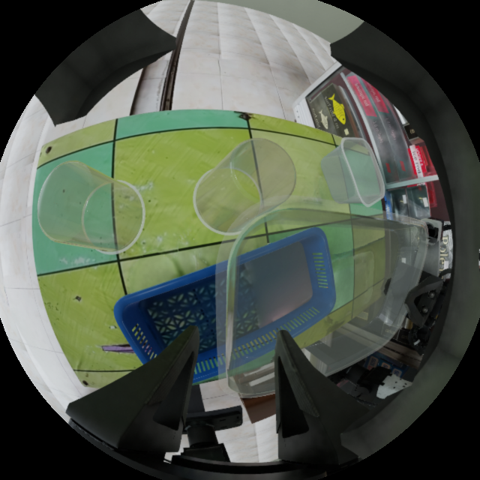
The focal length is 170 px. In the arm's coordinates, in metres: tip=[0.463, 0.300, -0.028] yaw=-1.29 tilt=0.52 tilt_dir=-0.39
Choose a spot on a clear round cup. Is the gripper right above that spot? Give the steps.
Clear round cup: pixel (105, 210)
Going straight down, the gripper lands at: (231, 325)
Error right in the picture ≈ -0.106 m
Error up in the picture ≈ 0.074 m
Picture right, in the arm's axes = (cos(yaw), sin(yaw)) = (cos(-1.29), sin(-1.29)) = (0.277, -0.961)
Picture up, in the arm's axes = (-sin(yaw), cos(yaw)) = (0.961, 0.277)
Move = error right × picture right + error up × picture up = -0.106 × (0.277, -0.961) + 0.074 × (0.961, 0.277) = (0.042, 0.122) m
New position = tip + move = (0.463, 0.300) + (0.042, 0.122) = (0.505, 0.422) m
Distance to move = √(0.042² + 0.122²) = 0.129 m
Lined up (within 0.02 m)? 0.129 ≥ 0.02, so no
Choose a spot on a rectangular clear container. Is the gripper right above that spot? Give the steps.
Rectangular clear container: pixel (266, 280)
Going straight down, the gripper lands at: (231, 325)
Error right in the picture ≈ 0.023 m
Error up in the picture ≈ 0.030 m
Picture right, in the arm's axes = (cos(yaw), sin(yaw)) = (cos(-1.29), sin(-1.29)) = (0.277, -0.961)
Picture up, in the arm's axes = (-sin(yaw), cos(yaw)) = (0.961, 0.277)
Move = error right × picture right + error up × picture up = 0.023 × (0.277, -0.961) + 0.030 × (0.961, 0.277) = (0.035, -0.014) m
New position = tip + move = (0.463, 0.300) + (0.035, -0.014) = (0.498, 0.286) m
Distance to move = √(0.035² + (-0.014)²) = 0.038 m
Lined up (within 0.02 m)? 0.038 ≥ 0.02, so no
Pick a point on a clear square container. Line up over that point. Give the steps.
Clear square container: pixel (354, 164)
Going straight down, the gripper lands at: (231, 325)
Error right in the picture ≈ 0.323 m
Error up in the picture ≈ 0.254 m
Picture right, in the arm's axes = (cos(yaw), sin(yaw)) = (cos(-1.29), sin(-1.29)) = (0.277, -0.961)
Picture up, in the arm's axes = (-sin(yaw), cos(yaw)) = (0.961, 0.277)
Move = error right × picture right + error up × picture up = 0.323 × (0.277, -0.961) + 0.254 × (0.961, 0.277) = (0.334, -0.240) m
New position = tip + move = (0.463, 0.300) + (0.334, -0.240) = (0.797, 0.060) m
Distance to move = √(0.334² + (-0.240)²) = 0.411 m
Already lined up (within 0.02 m)? 0.411 ≥ 0.02, so no
